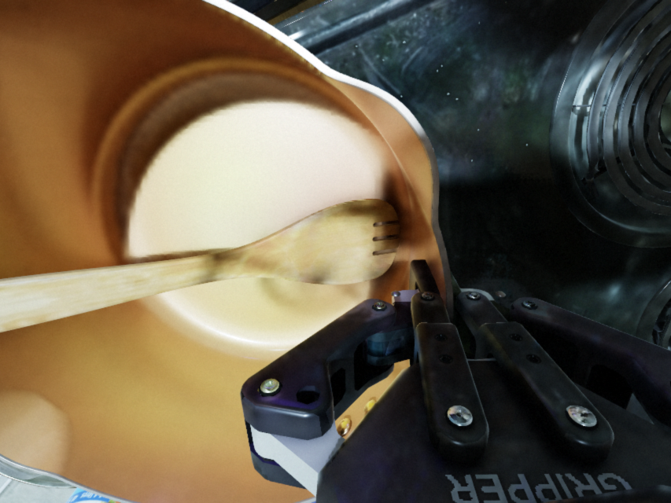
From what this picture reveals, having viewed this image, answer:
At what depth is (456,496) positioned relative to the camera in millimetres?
60

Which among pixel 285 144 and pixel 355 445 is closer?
pixel 355 445

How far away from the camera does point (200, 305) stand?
28.2 cm

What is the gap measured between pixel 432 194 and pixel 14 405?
0.740ft

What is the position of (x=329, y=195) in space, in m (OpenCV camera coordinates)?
(-0.003, -0.039, 0.236)

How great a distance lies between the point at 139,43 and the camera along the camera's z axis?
16.2cm

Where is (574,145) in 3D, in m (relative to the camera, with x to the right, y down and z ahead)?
(0.219, -0.097, 0.293)

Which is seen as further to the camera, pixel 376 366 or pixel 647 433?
pixel 376 366

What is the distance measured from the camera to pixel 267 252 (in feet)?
0.654

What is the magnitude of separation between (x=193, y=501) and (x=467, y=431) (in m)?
0.179

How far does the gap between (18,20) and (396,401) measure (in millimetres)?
166

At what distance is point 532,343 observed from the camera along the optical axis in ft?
0.292

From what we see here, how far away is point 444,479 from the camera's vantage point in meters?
0.063

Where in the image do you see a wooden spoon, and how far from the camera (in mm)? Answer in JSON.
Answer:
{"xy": [341, 231], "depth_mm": 219}

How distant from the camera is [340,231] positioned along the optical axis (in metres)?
0.219

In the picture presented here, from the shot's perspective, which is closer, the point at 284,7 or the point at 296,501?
the point at 296,501

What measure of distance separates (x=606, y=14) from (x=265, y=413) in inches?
13.46

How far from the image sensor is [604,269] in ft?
1.027
